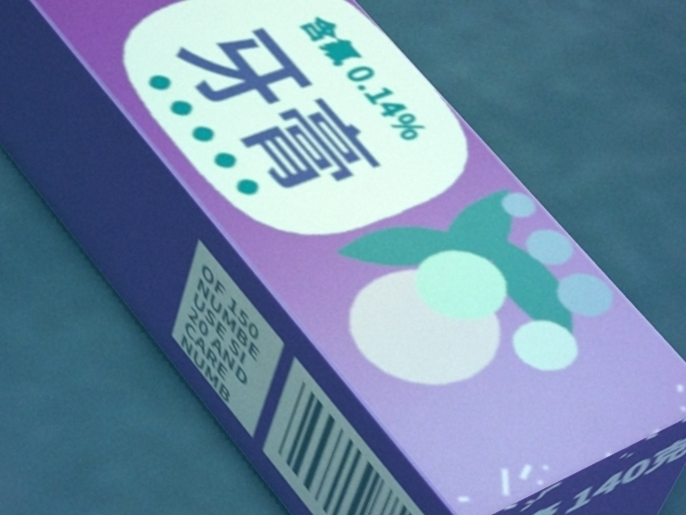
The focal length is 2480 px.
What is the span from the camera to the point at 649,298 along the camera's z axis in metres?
0.448

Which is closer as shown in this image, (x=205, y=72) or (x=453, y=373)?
(x=453, y=373)

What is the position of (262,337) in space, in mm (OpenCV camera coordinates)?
(-13, 12, 384)

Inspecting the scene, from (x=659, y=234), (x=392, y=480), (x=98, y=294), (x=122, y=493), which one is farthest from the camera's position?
(x=659, y=234)

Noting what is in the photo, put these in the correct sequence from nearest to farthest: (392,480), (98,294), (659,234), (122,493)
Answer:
(392,480) < (122,493) < (98,294) < (659,234)

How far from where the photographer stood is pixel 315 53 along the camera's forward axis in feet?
1.365

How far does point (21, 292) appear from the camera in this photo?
414mm

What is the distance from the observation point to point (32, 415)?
0.397 metres

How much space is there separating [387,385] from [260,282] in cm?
2.6

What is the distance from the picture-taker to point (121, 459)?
0.396m

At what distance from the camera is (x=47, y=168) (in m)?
0.422

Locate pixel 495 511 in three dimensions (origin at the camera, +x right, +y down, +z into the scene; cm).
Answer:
(2.2, 3.7, 36.0)

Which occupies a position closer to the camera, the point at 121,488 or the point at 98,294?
the point at 121,488

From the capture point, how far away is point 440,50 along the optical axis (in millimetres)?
479

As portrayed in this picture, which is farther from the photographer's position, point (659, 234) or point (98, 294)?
point (659, 234)

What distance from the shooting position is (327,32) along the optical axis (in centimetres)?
42.0

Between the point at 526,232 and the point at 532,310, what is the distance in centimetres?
1.7

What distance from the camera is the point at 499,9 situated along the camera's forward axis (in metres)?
0.492

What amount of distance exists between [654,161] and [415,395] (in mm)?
119

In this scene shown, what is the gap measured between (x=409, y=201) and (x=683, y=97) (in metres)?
0.108

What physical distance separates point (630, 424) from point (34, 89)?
117 millimetres

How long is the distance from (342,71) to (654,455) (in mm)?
84

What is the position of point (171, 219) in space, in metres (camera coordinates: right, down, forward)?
(-0.027, -0.006, 0.394)
